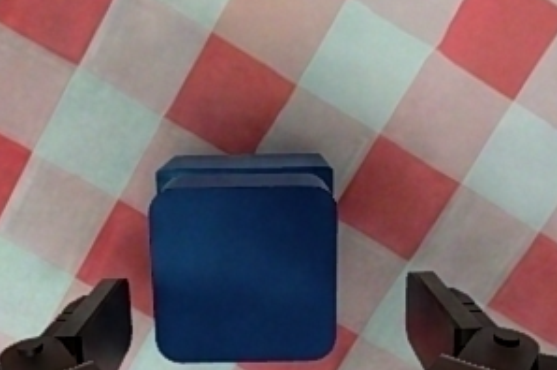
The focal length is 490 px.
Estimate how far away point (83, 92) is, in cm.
20.5
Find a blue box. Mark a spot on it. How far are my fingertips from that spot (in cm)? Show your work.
Where the fingertips would meet: pixel (267, 298), depth ~ 15.2 cm
Blue box: pixel (268, 271), depth ~ 15.7 cm
Forward = object depth - fingertip depth = 15.7 - 15.2 = 0.5 cm
Right of the fingertips ~ 0.0 cm
Down from the fingertips ~ -0.7 cm
Total distance = sqrt(forward**2 + right**2 + down**2) = sqrt(0.5**2 + 0.0**2 + (-0.7)**2) = 0.9 cm
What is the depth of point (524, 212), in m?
0.21
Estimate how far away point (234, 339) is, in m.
0.16
